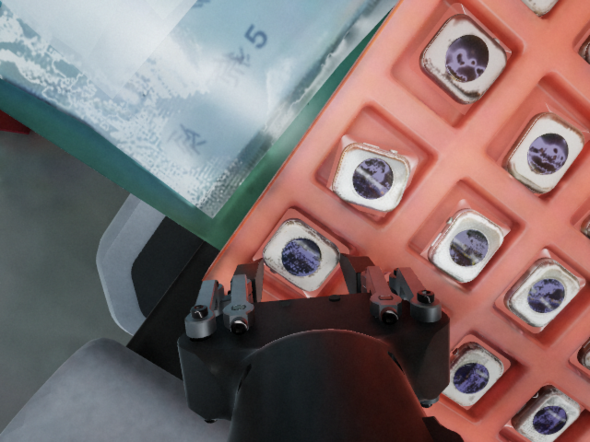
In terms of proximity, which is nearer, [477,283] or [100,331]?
[477,283]

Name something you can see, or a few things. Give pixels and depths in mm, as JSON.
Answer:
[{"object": "flat sheet", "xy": [96, 27], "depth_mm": 213}, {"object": "watch", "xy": [310, 262], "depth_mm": 228}]

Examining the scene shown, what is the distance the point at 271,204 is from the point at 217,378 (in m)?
0.13

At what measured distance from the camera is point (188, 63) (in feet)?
0.74

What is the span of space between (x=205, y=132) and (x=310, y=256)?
0.353ft

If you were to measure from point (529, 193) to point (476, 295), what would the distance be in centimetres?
7.4

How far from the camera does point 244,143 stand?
9.32 inches

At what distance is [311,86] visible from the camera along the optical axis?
23.0cm

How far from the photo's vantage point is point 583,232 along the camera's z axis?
0.24m

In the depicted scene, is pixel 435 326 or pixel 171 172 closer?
pixel 435 326

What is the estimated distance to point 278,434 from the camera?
0.204ft

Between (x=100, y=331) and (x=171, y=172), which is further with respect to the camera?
(x=100, y=331)

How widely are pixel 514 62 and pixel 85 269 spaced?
3.757 ft

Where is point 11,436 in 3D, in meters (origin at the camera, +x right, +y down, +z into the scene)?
(-0.144, 0.109, 0.179)

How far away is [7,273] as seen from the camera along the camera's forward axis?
3.407 feet

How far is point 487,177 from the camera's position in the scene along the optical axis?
0.722 feet

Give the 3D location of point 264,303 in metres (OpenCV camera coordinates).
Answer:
(-0.012, 0.033, 0.143)

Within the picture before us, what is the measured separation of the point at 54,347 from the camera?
3.603 feet
